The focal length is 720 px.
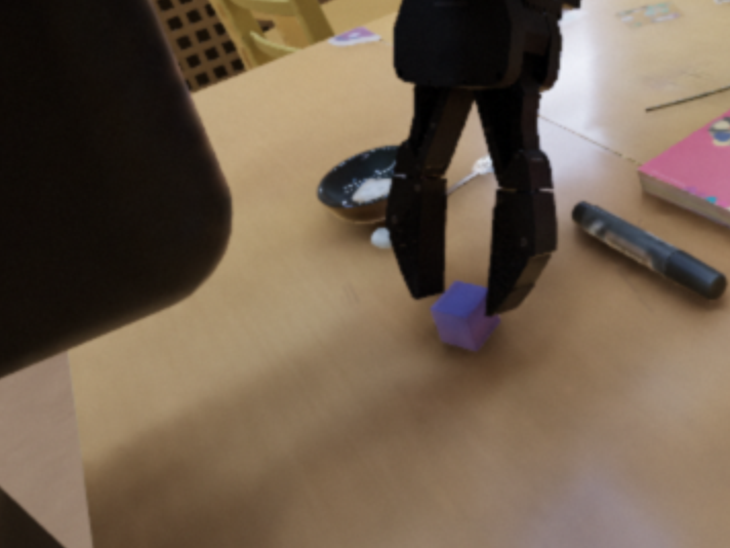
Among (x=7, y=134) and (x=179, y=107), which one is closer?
(x=7, y=134)

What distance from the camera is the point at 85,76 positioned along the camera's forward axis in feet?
0.761

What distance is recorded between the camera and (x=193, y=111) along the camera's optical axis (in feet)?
0.891

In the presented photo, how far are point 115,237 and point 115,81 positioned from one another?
50 mm

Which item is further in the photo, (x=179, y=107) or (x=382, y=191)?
(x=382, y=191)

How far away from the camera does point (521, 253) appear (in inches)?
15.31

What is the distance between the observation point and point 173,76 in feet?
0.850

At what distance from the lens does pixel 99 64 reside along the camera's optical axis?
0.233 metres

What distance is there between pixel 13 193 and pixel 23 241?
15mm

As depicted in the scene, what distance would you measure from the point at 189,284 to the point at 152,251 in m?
0.024

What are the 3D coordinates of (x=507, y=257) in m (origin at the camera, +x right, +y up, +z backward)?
(0.082, 0.010, -0.396)

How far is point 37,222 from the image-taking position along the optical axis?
243mm

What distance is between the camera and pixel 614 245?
45.8cm

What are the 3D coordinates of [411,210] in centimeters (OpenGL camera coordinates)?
(3.1, 3.9, -44.2)

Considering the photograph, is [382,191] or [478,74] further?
[382,191]

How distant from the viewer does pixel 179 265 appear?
269mm

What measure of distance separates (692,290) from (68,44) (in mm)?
338

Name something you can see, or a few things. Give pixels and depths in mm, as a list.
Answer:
- purple cube (454, 306): 433 mm
- dish (331, 191): 618 mm
- black marker (653, 249): 425 mm
- chair (236, 11): 1627 mm
